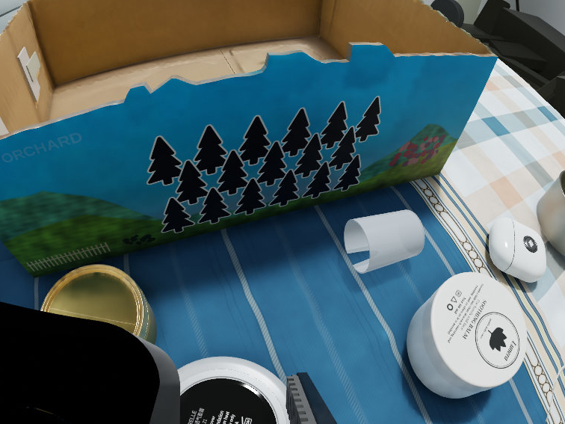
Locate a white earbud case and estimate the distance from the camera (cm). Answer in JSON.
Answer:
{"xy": [526, 256], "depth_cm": 21.9}

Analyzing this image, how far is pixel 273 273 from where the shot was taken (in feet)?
0.717

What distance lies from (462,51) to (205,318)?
262 millimetres

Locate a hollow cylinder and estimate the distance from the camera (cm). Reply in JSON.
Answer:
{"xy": [392, 242], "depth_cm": 20.5}

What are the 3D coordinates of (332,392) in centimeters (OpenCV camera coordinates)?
(3.0, 9.8, 17.6)

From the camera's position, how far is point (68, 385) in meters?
0.020

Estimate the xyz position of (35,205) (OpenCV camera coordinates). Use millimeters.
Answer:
(-130, -5, 154)

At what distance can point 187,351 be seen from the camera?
18.3cm

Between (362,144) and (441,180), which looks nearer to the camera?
(362,144)

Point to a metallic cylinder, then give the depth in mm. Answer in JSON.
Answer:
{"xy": [550, 220], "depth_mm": 252}

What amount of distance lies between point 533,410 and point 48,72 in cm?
53.5

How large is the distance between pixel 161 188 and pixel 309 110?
0.295ft

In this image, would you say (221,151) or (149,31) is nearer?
(221,151)

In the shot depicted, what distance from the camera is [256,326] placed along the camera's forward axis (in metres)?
0.196

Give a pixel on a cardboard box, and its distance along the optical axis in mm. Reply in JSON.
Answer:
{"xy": [45, 149], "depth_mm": 132}

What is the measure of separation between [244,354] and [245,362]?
0.028m

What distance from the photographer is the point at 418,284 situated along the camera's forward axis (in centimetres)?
22.1

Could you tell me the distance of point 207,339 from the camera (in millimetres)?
188

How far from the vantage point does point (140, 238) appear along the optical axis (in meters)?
0.210

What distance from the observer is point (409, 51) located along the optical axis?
0.918ft

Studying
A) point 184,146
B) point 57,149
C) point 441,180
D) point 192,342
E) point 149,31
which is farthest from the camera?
point 149,31
